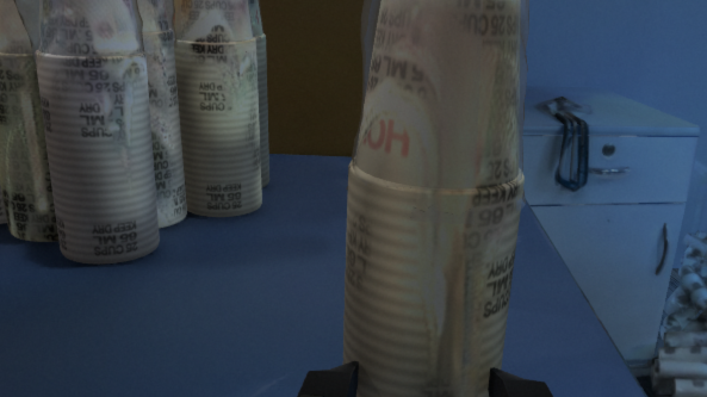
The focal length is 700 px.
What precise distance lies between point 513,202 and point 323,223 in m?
0.305

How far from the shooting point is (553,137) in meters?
1.654

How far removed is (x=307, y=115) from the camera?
1.588 m

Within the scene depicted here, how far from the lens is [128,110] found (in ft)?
1.349

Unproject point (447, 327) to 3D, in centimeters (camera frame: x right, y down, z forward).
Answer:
(2.9, 3.9, 21.0)

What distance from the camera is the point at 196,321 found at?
0.367 meters

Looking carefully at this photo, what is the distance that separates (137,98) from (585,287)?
1603 mm

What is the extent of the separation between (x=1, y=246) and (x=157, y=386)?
19.9 cm

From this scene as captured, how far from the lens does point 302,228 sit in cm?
49.5

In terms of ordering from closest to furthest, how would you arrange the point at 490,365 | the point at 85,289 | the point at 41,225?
the point at 490,365
the point at 85,289
the point at 41,225

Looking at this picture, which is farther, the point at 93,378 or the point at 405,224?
the point at 93,378

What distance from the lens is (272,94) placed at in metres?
1.561

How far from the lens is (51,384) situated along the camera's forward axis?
31.3cm

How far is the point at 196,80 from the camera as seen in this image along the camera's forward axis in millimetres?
478

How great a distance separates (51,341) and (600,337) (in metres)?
0.271

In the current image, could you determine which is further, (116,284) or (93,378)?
(116,284)

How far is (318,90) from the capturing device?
61.98 inches

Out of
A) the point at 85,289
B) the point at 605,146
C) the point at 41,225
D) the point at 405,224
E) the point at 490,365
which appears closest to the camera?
the point at 405,224

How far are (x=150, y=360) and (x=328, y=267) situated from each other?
132 millimetres

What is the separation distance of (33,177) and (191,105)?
104 millimetres

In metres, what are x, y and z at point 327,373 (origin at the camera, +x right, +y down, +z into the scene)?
(-0.007, 0.049, 0.196)

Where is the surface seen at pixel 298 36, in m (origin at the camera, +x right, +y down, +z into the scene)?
(-0.111, -0.341, 1.531)
